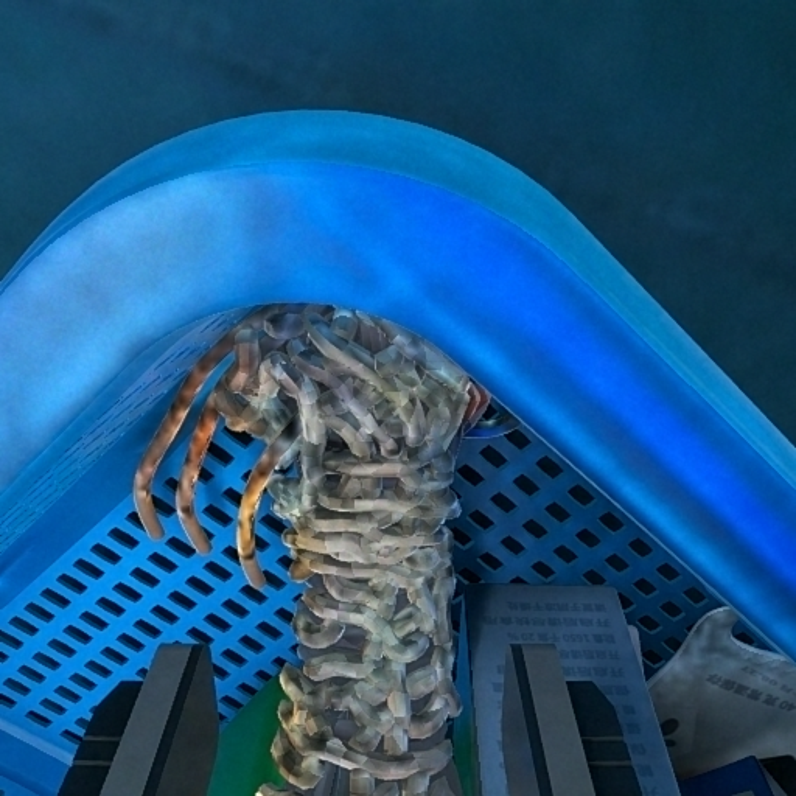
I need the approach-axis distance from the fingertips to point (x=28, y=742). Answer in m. 0.090
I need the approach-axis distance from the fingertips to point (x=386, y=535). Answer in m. 0.055
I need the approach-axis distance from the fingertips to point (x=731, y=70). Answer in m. 0.077
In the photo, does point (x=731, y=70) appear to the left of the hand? nope
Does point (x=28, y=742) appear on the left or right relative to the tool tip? left
